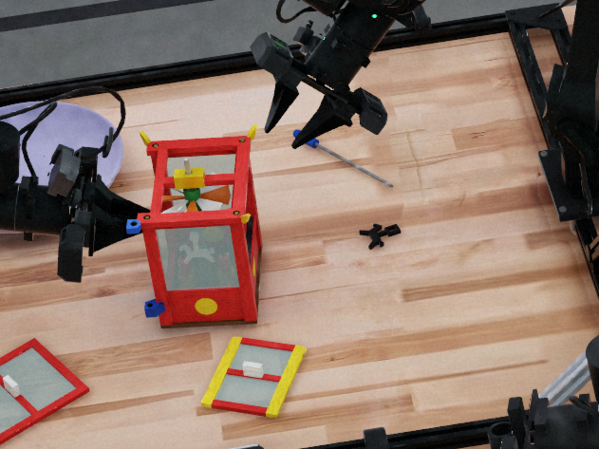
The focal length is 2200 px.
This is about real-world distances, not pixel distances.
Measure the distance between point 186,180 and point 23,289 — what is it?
0.928 ft

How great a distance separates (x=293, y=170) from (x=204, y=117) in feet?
0.562

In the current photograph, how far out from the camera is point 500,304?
100.09 inches

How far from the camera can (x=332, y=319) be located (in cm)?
255.1

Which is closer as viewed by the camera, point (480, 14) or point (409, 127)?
point (409, 127)

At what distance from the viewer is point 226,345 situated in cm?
253.6

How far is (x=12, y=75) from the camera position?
4268mm

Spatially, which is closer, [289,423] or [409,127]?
[289,423]

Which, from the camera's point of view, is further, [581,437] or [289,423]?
[289,423]

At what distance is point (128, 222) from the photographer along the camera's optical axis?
2457mm

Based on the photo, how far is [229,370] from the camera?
2494 mm

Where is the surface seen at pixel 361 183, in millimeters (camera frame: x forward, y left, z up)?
(2734, -77, 51)

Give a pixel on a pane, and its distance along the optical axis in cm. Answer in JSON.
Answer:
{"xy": [264, 372], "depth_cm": 248.9}

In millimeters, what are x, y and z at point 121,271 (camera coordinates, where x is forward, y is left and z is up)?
(2652, 215, -57)

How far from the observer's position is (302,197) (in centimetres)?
272.5

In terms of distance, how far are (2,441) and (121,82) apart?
0.648 meters

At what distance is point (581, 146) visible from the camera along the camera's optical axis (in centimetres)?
255.6

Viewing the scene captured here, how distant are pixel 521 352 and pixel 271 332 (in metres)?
0.292
